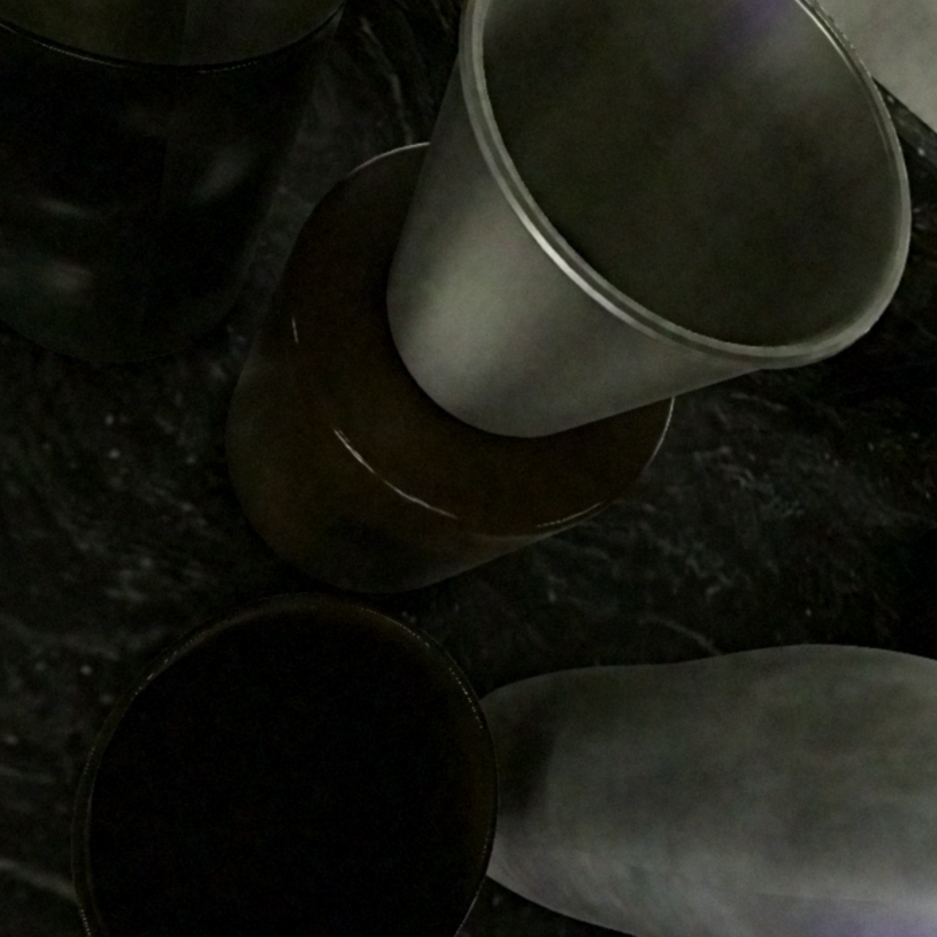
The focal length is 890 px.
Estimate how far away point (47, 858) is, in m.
0.24
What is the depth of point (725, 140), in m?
0.19
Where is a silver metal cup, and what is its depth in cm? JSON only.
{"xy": [663, 253], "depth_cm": 21.5}
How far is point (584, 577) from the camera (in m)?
0.34
